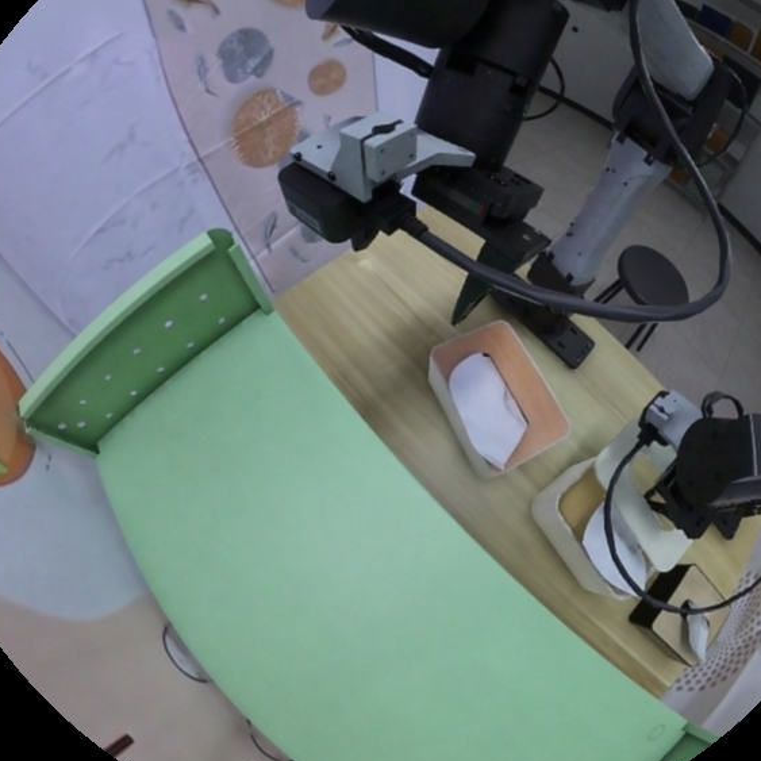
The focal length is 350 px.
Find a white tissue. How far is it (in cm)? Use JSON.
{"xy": [492, 438], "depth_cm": 37.2}
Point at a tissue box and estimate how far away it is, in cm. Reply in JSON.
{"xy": [461, 433], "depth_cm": 43.9}
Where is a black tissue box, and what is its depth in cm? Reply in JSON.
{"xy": [645, 614], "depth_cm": 30.2}
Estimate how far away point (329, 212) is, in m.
0.126
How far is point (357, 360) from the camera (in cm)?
53.2
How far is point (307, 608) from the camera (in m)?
0.154
